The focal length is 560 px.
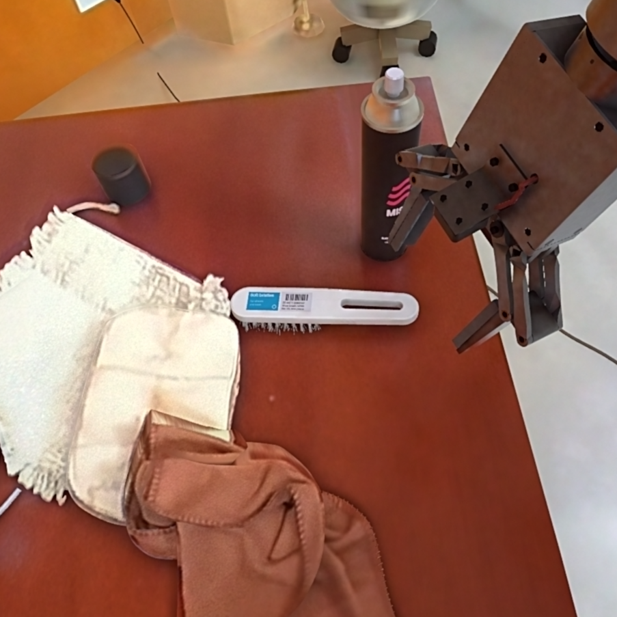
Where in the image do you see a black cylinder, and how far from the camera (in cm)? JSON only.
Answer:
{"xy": [128, 174], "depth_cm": 63.2}

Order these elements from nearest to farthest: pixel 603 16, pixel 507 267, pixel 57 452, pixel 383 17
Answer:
pixel 603 16 < pixel 507 267 < pixel 57 452 < pixel 383 17

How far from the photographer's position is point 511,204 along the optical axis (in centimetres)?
30.3

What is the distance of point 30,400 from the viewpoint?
0.518 metres

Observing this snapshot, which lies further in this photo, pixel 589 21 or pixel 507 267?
pixel 507 267

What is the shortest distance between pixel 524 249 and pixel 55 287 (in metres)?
0.467

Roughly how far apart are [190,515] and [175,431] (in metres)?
0.069

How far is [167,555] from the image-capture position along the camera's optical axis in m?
0.427

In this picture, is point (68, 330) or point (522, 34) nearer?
point (522, 34)

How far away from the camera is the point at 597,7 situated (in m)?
0.230

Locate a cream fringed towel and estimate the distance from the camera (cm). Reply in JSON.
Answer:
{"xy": [37, 398], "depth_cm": 51.9}

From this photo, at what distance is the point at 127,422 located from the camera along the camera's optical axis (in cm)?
47.5

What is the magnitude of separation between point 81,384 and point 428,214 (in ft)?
1.143

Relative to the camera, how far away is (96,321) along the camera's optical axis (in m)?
0.554

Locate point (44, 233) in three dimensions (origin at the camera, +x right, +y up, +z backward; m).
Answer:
(-0.283, 0.080, -0.625)

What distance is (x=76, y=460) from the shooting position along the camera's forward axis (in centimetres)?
46.6

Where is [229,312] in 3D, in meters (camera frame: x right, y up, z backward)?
(-0.075, -0.005, -0.549)

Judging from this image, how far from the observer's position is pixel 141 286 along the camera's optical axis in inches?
22.72

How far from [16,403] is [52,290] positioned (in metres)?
0.122
